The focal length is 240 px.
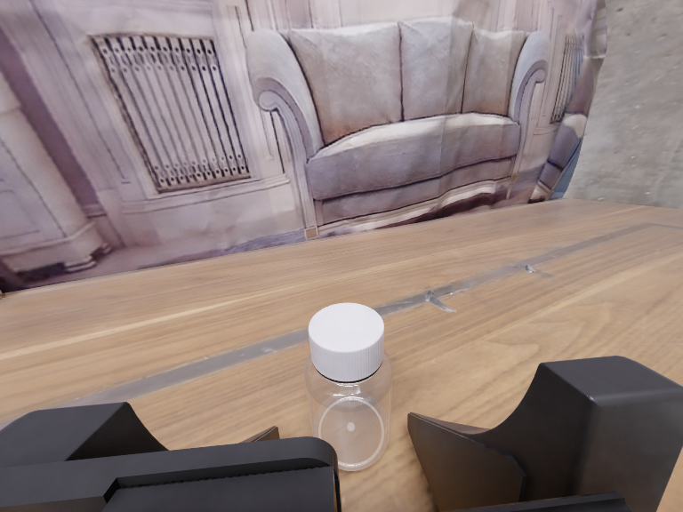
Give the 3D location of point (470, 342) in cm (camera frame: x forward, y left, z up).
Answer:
(20.9, -11.3, -7.6)

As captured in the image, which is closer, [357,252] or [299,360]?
[299,360]

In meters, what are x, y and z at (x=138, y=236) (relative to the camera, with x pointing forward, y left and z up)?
(0.378, 0.321, 0.032)

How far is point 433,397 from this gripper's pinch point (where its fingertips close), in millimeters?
67

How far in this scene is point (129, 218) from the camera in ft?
1.197

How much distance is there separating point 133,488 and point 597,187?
1.093 metres

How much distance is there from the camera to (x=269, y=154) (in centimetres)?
41.4

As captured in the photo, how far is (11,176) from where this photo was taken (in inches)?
11.97

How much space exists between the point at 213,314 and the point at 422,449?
23.8 cm

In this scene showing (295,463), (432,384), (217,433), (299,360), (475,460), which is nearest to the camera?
(295,463)

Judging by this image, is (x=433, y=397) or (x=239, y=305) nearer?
(x=433, y=397)

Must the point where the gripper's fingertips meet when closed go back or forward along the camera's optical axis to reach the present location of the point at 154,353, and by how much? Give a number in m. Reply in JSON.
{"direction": "forward", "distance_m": 0.078}

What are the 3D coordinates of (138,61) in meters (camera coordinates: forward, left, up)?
(0.305, 0.259, 0.248)

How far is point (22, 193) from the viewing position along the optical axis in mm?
313

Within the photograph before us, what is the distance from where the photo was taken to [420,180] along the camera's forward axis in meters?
0.535

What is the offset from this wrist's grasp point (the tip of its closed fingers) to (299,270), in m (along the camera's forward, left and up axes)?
(0.226, 0.066, 0.075)

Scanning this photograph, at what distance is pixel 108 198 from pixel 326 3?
1.464 feet

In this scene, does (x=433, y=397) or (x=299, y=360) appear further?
(x=299, y=360)

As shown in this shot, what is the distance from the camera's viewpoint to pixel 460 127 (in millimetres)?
561

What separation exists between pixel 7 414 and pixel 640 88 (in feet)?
4.042

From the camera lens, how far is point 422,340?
21.5cm

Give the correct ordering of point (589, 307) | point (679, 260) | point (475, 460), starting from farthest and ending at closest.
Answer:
point (679, 260), point (589, 307), point (475, 460)

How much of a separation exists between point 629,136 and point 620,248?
533 millimetres

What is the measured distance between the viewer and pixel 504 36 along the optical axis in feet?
1.747

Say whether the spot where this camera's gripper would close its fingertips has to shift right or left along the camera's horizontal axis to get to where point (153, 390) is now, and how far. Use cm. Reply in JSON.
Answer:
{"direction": "left", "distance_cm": 14.2}

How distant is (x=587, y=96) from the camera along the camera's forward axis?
0.637 metres

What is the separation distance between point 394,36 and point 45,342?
2.046ft
